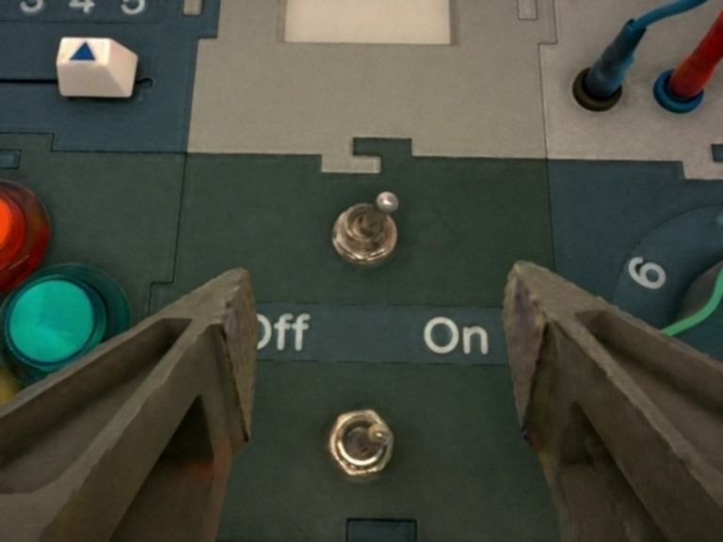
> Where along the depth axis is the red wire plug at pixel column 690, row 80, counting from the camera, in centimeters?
about 18.9 centimeters
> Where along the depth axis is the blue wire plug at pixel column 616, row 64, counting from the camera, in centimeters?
about 18.2 centimeters
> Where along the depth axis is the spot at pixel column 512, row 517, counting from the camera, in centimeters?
about 16.5 centimeters
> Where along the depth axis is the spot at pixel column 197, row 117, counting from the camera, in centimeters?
about 19.7 centimeters
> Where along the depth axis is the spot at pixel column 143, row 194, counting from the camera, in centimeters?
about 18.9 centimeters
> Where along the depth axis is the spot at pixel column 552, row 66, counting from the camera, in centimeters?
about 20.2 centimeters
